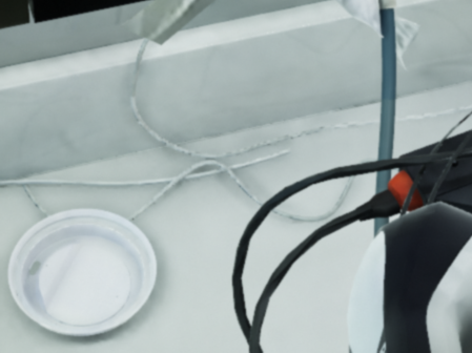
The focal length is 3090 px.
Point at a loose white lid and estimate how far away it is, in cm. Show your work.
Location: (107, 269)
Endpoints: (8, 272), (156, 272)
Span in pixels = 156 - 8 = 148 px
Actual span ~ 9.3 cm
Depth = focal length * actual span / span in pixels = 3090 * 9.3 / 148 = 194.2 cm
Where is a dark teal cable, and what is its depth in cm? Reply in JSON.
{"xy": [394, 46], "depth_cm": 179.2}
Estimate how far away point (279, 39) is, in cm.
197.5
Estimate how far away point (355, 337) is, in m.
1.503
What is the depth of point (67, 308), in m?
1.958
